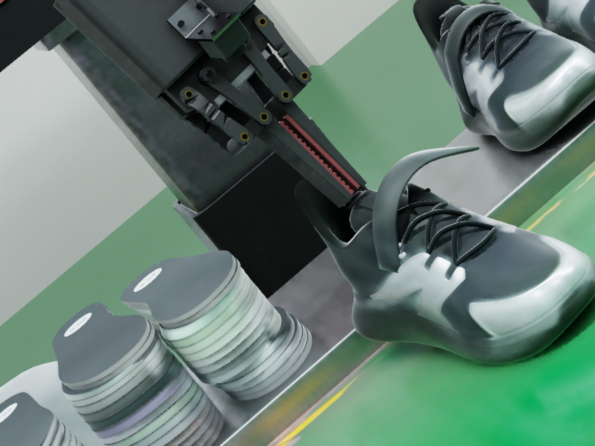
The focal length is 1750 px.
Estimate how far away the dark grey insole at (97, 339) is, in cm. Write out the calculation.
Real size ≈ 6.9 cm
Opposite edges: (58, 372), (128, 315)
Size in the image = √((128 − 58)² + (372 − 315)²) = 90 px
Depth = focal length × real size ÷ size in the image = 1750 × 6.9 ÷ 90 = 134.2 cm
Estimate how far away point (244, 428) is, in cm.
125.8
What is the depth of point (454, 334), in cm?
112.8
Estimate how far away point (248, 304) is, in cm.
126.9
